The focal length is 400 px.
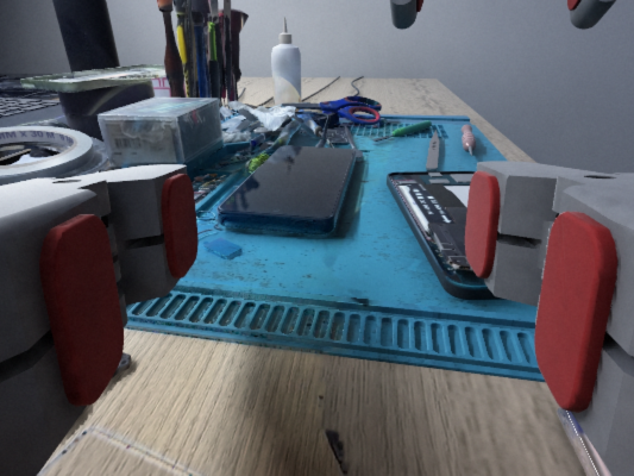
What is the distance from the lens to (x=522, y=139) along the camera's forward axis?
105.6 cm

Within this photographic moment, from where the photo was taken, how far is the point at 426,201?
259mm

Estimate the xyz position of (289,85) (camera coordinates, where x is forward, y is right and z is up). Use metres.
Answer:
(0.570, -0.039, 0.220)

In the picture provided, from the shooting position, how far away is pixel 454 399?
13.4cm

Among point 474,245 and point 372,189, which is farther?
point 372,189

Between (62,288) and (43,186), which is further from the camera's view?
(43,186)

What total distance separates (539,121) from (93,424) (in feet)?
3.84

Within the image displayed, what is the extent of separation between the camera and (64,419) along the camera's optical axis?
6.2cm

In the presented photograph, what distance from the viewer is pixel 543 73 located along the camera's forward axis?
979 mm

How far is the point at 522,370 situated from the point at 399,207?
0.482ft

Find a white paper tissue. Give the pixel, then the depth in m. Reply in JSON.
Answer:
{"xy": [275, 120], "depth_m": 0.379}

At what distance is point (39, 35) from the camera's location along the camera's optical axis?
1.10m

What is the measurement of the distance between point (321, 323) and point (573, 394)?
0.372 feet

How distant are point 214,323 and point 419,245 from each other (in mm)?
121

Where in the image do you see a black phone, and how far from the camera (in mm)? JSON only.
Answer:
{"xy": [287, 198], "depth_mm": 253}

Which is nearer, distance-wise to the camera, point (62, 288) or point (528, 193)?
point (62, 288)

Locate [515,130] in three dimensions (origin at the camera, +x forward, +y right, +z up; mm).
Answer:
(1048, 524, 284)

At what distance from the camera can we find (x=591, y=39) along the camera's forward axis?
3.064ft

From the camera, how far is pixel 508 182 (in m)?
0.10
